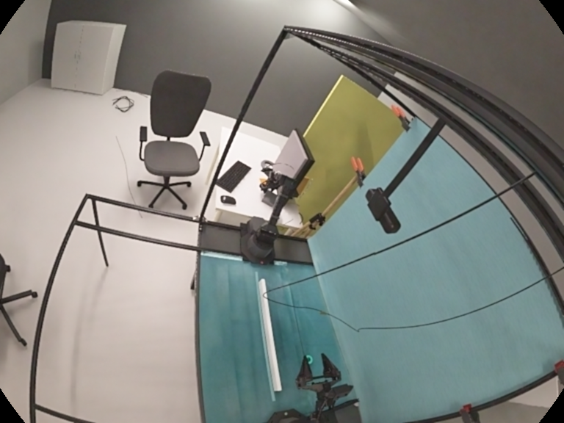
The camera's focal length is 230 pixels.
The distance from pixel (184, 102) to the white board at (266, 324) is 1.87 m.
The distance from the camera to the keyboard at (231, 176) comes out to 1.59 m.
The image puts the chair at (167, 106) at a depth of 1.70 m.
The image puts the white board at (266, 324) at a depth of 0.94 m.
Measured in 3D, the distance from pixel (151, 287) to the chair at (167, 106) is 1.51 m.
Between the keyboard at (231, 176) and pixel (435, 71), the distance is 1.54 m.
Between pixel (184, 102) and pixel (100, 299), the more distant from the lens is pixel (184, 102).
